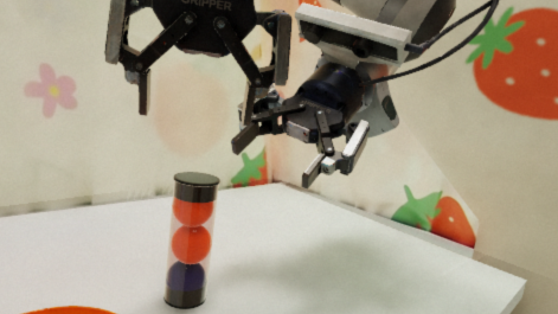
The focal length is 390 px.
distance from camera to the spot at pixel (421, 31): 47 cm
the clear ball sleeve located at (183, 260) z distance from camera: 39 cm
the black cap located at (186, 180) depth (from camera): 38 cm
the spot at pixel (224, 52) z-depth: 33 cm
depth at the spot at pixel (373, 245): 65 cm
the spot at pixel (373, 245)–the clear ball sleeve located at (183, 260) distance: 37 cm
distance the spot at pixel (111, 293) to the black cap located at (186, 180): 15 cm
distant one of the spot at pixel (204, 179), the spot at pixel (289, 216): the spot at pixel (289, 216)
